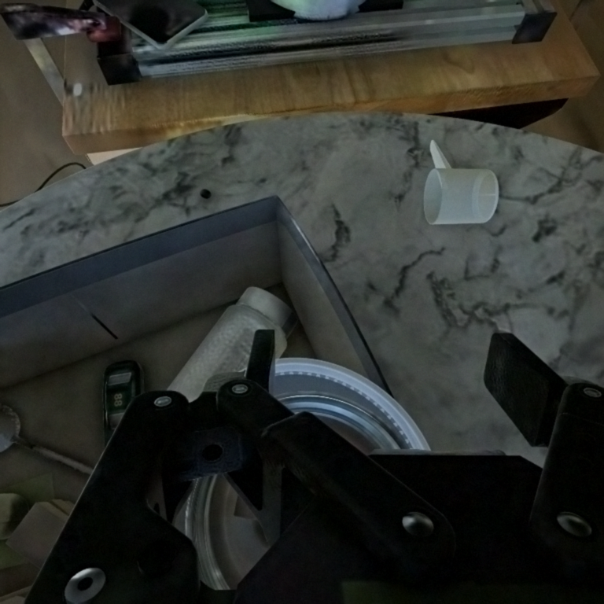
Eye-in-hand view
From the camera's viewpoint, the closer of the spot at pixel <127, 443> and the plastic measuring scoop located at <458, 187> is the spot at pixel <127, 443>.
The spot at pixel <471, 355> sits 35 centimetres from the camera.
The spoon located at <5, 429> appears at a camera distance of 31 centimetres.
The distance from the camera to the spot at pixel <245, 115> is 48 centimetres.
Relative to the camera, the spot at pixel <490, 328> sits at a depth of 36 centimetres.
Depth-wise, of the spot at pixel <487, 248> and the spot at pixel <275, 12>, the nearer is the spot at pixel <487, 248>.
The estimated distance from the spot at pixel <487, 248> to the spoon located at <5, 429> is 40 centimetres.
